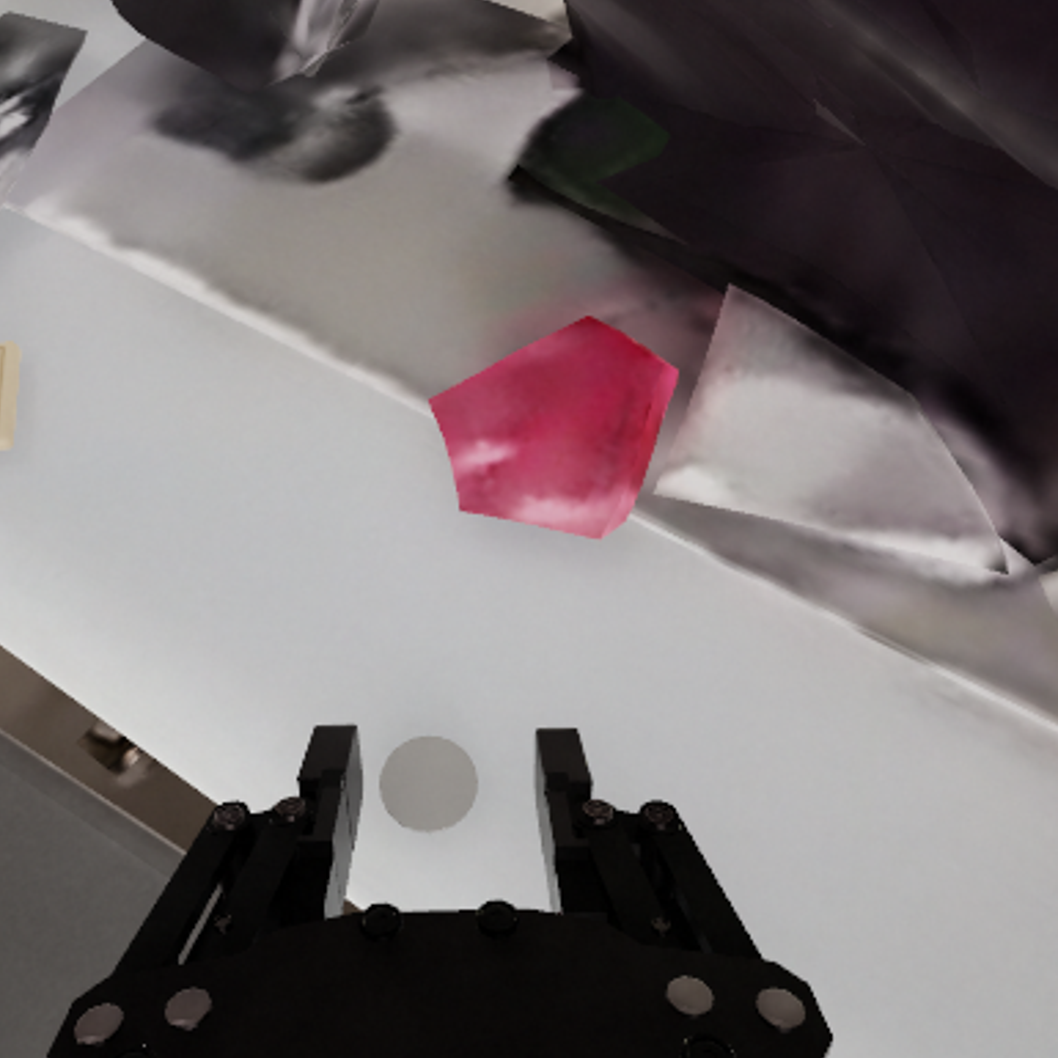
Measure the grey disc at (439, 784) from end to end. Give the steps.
True span ≈ 2.3 cm
Edge pixels: (379, 784), (477, 784)
Apparent span = 477 − 379 = 98 px
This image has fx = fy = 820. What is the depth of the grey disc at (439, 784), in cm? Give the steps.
Distance = focal length × true span / apparent span = 820 × 2.3 / 98 = 19.2 cm
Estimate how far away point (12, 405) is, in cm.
23.3
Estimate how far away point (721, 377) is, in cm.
22.6
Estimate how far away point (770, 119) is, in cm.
24.4
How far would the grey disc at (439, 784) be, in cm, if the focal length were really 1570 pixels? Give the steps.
Distance = focal length × true span / apparent span = 1570 × 2.3 / 98 = 36.8 cm
